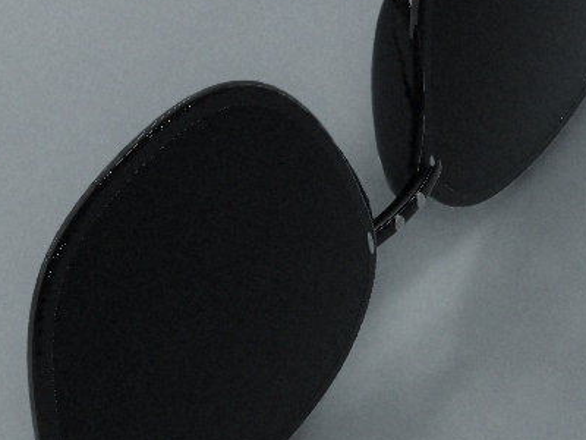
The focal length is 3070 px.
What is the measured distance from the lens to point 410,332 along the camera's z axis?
1.396ft

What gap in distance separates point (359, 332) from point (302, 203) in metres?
0.036

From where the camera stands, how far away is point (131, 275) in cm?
37.3

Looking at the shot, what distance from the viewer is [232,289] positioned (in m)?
0.388

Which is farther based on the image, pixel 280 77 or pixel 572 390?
pixel 280 77

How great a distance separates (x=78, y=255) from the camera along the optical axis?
1.200 ft

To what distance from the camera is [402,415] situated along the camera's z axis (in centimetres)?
41.5

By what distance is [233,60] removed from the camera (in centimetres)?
46.4

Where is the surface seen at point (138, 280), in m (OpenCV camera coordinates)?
(-0.019, 0.007, 0.374)

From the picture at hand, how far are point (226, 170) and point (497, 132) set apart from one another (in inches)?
2.54

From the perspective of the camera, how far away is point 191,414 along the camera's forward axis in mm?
389

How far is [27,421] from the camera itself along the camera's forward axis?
0.414 meters

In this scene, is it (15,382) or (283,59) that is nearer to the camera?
(15,382)

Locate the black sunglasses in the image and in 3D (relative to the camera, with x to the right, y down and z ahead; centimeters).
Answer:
[183, 291], at (-1.4, 0.9, 38.1)

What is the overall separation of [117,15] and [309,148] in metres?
0.085

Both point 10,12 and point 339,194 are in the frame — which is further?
point 10,12

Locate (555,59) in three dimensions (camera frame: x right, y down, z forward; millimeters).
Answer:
(38, -23, 443)
